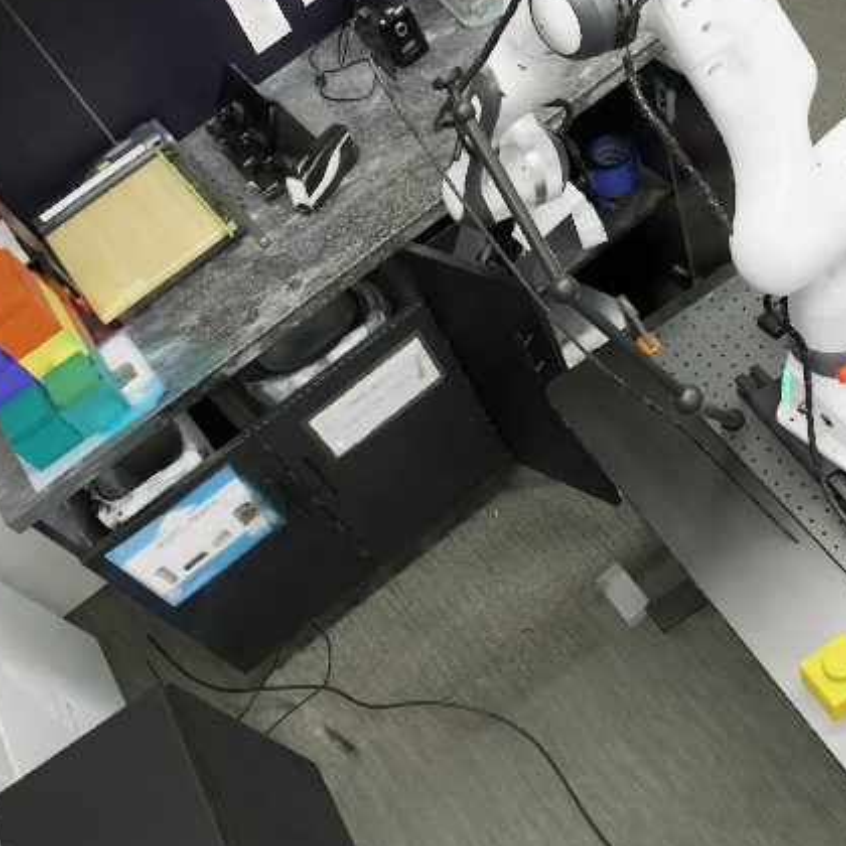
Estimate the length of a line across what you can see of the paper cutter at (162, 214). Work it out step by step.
Actual size ≈ 31.7 cm
Edges: (72, 277), (213, 180)
Apparent size = √((213 − 72)² + (277 − 180)²) = 171 px
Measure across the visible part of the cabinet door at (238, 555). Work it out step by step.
Actual size ≈ 39.0 cm
Edges: (161, 617), (312, 497)
Apparent size = √((312 − 161)² + (617 − 497)²) = 193 px
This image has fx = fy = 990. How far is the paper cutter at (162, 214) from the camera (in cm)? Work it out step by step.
Depth = focal length × actual size / apparent size = 990 × 31.7 / 171 = 183.5 cm
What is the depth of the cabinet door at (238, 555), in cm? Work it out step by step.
Depth = focal length × actual size / apparent size = 990 × 39.0 / 193 = 200.1 cm
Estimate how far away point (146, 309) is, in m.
1.812
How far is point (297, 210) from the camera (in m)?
1.828
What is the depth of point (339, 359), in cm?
187.4
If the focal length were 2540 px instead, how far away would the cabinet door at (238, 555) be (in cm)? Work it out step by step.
Depth = focal length × actual size / apparent size = 2540 × 39.0 / 193 = 513.3 cm
